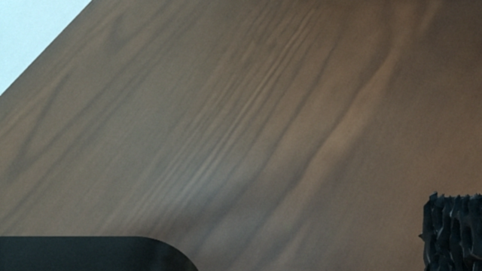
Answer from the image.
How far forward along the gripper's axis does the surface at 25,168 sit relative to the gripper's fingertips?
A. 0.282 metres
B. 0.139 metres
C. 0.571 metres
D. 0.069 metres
A.
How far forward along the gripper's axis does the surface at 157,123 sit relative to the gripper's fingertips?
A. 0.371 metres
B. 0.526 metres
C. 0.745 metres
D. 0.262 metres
D.
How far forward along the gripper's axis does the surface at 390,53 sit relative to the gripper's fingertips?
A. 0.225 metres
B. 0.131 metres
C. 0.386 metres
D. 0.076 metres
A.
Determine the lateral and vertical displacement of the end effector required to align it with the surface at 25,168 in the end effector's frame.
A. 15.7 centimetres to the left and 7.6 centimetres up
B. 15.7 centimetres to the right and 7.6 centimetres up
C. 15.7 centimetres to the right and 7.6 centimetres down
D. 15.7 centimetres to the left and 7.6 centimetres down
D.
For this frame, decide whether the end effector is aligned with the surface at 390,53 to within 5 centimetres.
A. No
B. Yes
A.
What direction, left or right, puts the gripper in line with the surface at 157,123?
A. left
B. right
A.
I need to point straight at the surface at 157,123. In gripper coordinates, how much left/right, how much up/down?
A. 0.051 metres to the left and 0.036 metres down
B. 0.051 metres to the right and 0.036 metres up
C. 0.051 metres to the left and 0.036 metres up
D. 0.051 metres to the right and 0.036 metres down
A.
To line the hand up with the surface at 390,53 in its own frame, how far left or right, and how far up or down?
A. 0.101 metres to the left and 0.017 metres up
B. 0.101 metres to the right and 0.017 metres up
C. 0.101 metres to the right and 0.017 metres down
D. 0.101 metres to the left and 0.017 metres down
B.
